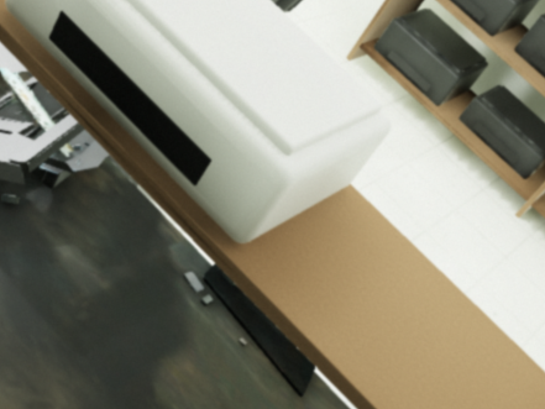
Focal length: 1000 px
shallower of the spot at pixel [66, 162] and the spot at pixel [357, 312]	The spot at pixel [357, 312].
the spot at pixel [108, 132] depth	117.9 cm.
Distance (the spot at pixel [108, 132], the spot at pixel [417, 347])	44.1 cm.
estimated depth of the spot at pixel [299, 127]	112.1 cm.
